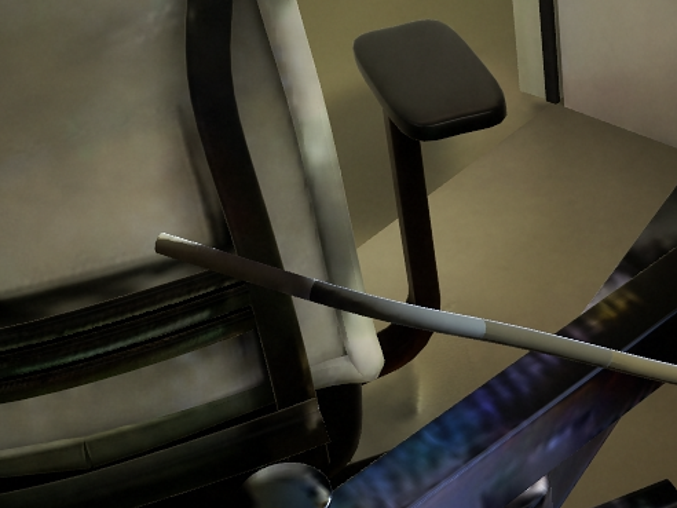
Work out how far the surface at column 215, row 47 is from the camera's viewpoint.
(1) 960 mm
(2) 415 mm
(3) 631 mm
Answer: (1)
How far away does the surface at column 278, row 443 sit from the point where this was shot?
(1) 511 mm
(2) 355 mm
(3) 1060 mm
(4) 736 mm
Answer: (3)
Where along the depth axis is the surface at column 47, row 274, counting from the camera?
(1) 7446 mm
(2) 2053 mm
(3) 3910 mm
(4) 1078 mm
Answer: (4)
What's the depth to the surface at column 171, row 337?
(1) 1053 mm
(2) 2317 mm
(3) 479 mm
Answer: (1)
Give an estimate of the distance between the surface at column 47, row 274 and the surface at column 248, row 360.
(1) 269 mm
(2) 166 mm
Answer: (2)
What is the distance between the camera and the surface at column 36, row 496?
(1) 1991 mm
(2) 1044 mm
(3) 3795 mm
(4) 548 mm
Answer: (2)
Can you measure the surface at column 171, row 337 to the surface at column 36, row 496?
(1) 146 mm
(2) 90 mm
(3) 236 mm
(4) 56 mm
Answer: (1)
